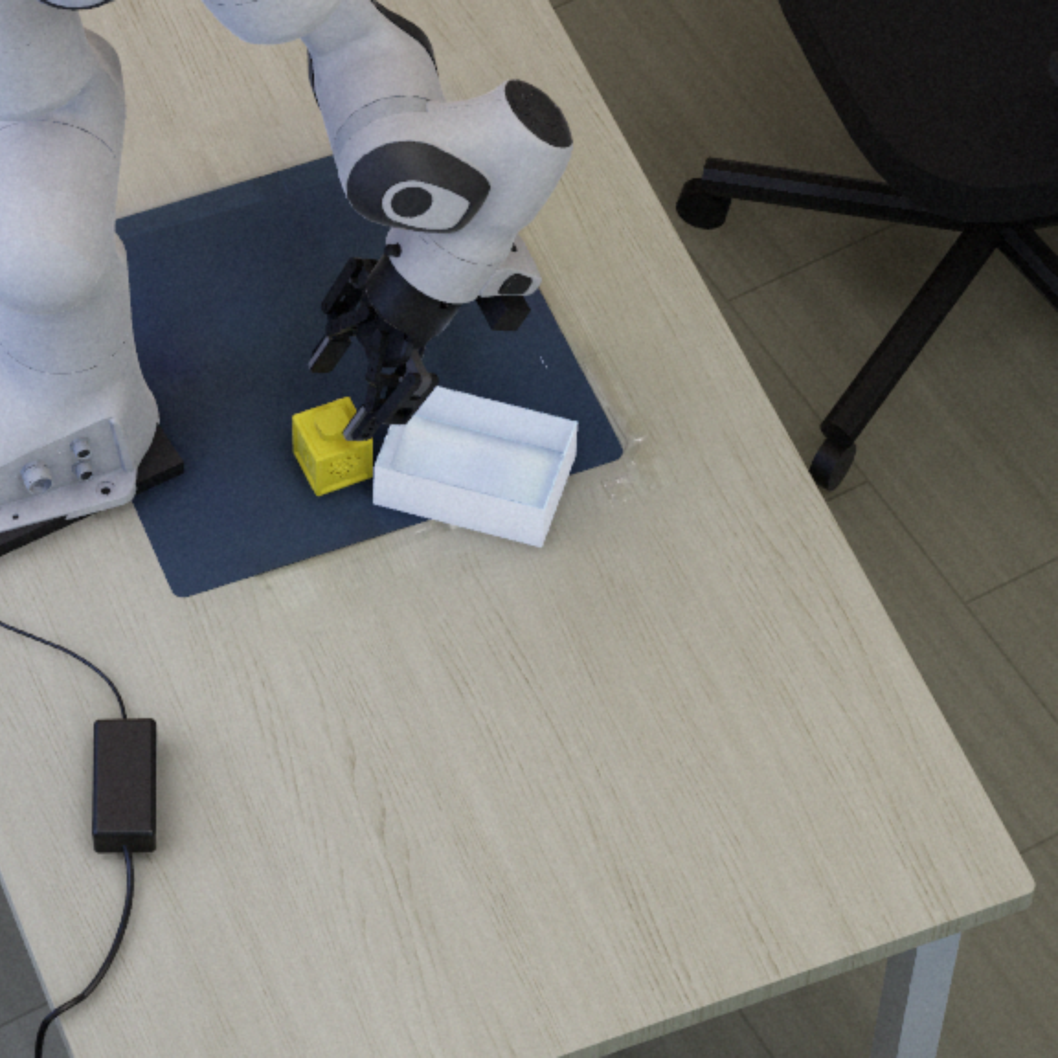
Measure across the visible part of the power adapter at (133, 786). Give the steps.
Actual size ≈ 5.2 cm
Edge pixels: (91, 786), (157, 786)
Size in pixels = 157 - 91 = 66 px
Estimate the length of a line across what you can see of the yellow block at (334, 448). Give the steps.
Actual size ≈ 7.2 cm
Edge pixels: (319, 405), (347, 486)
Size in pixels = √((347 - 319)² + (486 - 405)²) = 86 px
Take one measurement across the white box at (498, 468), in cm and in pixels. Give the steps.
Actual size ≈ 15.3 cm
Edge pixels: (385, 439), (563, 485)
Size in pixels = √((563 - 385)² + (485 - 439)²) = 184 px
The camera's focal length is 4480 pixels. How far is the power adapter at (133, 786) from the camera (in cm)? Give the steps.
Distance = focal length × actual size / size in pixels = 4480 × 5.2 / 66 = 353.0 cm
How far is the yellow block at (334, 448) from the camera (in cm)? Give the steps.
Distance = focal length × actual size / size in pixels = 4480 × 7.2 / 86 = 375.1 cm
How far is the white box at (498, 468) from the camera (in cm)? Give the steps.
Distance = focal length × actual size / size in pixels = 4480 × 15.3 / 184 = 372.5 cm
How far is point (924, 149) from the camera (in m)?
4.264
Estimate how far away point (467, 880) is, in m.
3.497
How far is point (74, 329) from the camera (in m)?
3.550
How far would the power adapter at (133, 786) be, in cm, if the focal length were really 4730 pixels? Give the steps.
Distance = focal length × actual size / size in pixels = 4730 × 5.2 / 66 = 372.7 cm
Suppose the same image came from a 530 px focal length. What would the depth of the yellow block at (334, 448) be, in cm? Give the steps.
Distance = focal length × actual size / size in pixels = 530 × 7.2 / 86 = 44.4 cm
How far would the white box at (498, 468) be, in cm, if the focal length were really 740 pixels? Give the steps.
Distance = focal length × actual size / size in pixels = 740 × 15.3 / 184 = 61.5 cm
